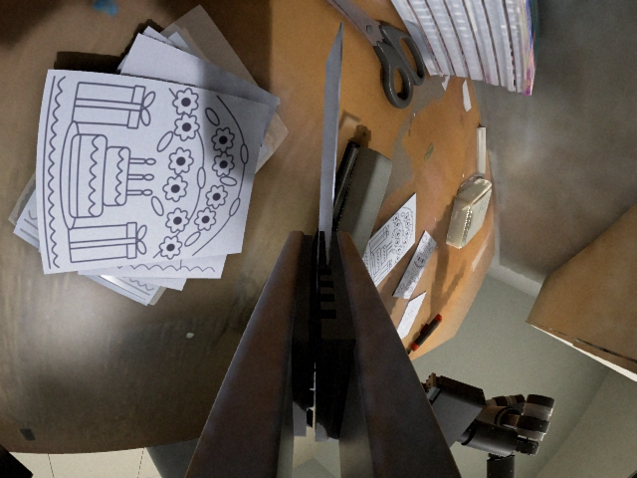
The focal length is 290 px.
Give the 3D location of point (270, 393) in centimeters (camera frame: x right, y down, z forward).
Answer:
(-0.4, 1.4, 2.3)

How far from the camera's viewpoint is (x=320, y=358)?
0.032 metres

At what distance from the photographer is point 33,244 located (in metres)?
0.091

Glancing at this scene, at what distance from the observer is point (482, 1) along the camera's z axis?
5.76 inches

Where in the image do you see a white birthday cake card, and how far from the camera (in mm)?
(106,139), 99 mm

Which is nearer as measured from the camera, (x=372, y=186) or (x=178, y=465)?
(x=372, y=186)

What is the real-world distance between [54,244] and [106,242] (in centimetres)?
2.9

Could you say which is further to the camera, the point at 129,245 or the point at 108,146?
the point at 129,245

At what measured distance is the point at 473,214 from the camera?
0.510 meters

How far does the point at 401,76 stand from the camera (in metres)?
0.248

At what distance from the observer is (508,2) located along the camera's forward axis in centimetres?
13.1

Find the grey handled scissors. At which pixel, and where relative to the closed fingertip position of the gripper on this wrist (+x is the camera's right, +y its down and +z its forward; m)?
[364, 23], offset (0.037, -0.182, 0.111)

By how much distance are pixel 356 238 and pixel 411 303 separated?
375mm

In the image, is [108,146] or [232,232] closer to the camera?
[108,146]

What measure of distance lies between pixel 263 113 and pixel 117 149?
8.3cm

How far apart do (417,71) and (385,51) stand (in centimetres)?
8.1

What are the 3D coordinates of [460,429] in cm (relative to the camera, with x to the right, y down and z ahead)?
(20.6, 27.7, 31.7)

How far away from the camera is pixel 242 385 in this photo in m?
0.024

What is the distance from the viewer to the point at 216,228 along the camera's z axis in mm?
162
